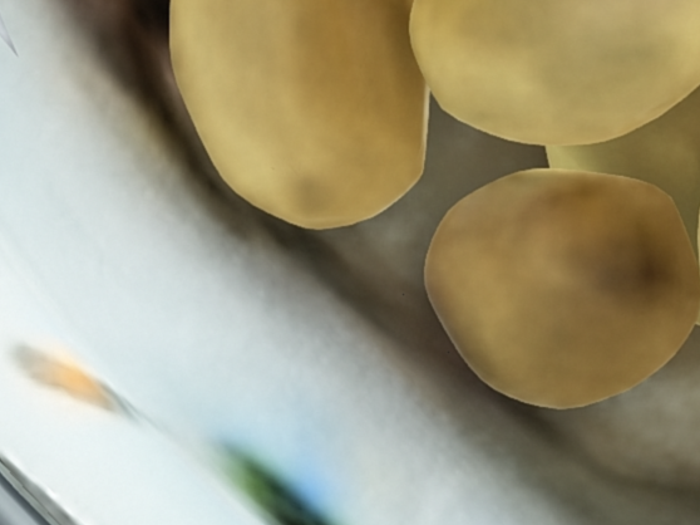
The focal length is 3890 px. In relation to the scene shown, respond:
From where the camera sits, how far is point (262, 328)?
1.978 feet

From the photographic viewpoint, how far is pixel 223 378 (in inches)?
23.24

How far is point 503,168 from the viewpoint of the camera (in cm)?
65.1

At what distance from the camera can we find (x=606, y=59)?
0.578 metres

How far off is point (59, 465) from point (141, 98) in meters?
0.091

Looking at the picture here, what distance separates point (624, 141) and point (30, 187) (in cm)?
9.6

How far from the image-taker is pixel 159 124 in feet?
2.026

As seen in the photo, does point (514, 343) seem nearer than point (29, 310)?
No

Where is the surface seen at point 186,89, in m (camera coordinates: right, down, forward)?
(-0.026, -0.027, 0.617)

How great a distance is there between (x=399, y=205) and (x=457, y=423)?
46mm

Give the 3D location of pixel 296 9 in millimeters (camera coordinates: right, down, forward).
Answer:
(-8, -39, 603)

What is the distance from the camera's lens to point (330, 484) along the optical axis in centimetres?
58.7

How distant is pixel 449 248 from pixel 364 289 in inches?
0.94

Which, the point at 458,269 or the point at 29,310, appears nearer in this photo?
the point at 29,310

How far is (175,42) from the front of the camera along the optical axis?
619 mm

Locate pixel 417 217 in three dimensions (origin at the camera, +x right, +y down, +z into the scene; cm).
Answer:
(1.1, -0.7, 64.2)

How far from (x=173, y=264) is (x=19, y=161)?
0.029m

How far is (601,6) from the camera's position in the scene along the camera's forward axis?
0.576 metres

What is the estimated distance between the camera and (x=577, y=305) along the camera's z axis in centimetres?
59.6

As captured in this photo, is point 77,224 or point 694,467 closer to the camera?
point 77,224

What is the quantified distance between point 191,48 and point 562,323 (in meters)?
0.074
